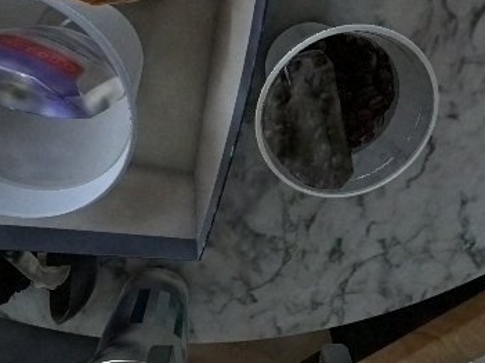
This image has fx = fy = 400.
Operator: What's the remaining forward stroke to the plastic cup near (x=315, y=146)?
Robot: Roughly 122 millimeters.
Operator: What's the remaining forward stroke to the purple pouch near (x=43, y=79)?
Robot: Roughly 117 millimeters.
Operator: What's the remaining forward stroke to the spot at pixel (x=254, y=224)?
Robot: Roughly 250 millimeters.
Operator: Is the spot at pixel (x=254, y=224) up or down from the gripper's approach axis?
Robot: In the gripper's own frame, pointing straight at the spot at pixel (x=254, y=224) requires the gripper to move down.
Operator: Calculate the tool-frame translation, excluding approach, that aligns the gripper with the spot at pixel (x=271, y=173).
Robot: Go 28 millimeters to the right and 50 millimeters down.
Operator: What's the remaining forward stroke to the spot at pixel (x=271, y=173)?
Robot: Roughly 247 millimeters.
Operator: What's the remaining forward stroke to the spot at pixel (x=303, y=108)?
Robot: Roughly 119 millimeters.
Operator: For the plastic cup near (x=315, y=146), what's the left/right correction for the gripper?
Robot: Roughly 40 millimeters to the right.
